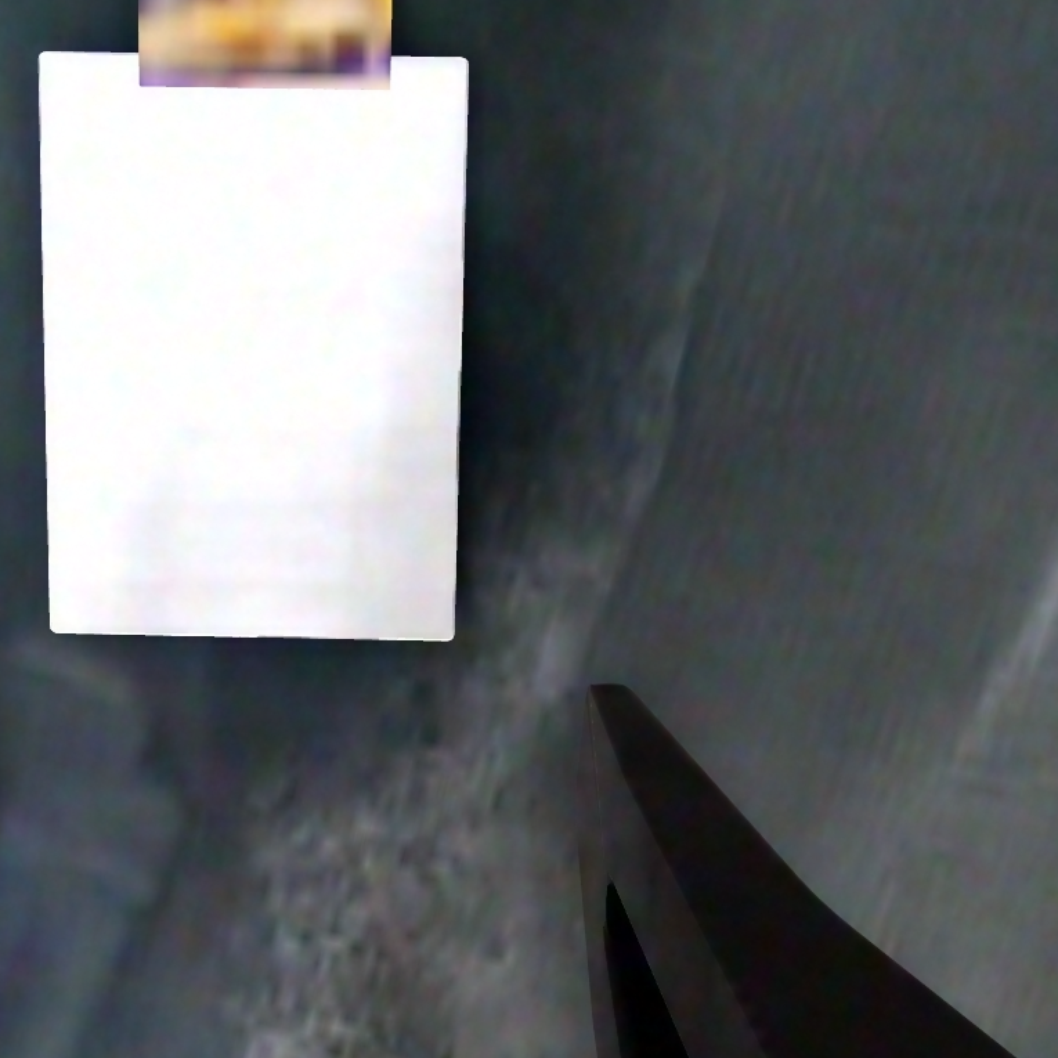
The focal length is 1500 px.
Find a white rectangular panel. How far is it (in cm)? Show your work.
Pixel: (288, 466)
Opposite edges: (43, 303), (463, 309)
Span in pixels = sqrt((463 - 43)^2 + (309 - 303)^2) = 420 px
True span: about 4.1 cm
Depth = focal length * true span / span in pixels = 1500 * 4.1 / 420 = 14.6 cm
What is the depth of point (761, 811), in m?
0.158
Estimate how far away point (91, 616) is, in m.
0.153
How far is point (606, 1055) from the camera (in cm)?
10.8
